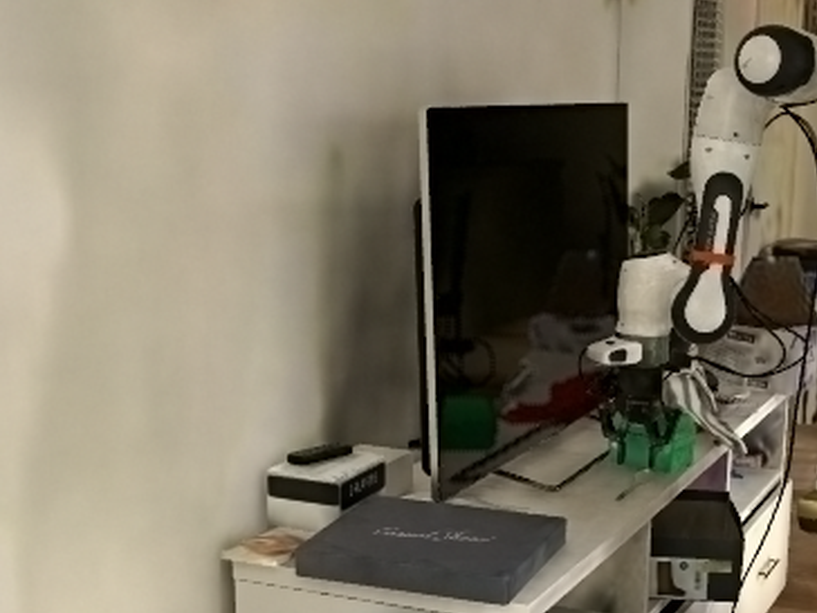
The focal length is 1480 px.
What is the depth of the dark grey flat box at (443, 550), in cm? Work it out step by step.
True span ~ 32.7 cm
Endpoints: (314, 535), (547, 563)
Apparent span = sqrt((547 - 314)**2 + (563 - 535)**2) = 235 px
Distance from the camera = focal length * true span / apparent span = 1480 * 32.7 / 235 = 205.9 cm
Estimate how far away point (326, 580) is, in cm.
203.1
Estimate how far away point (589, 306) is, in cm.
282.9
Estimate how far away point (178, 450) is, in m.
1.972
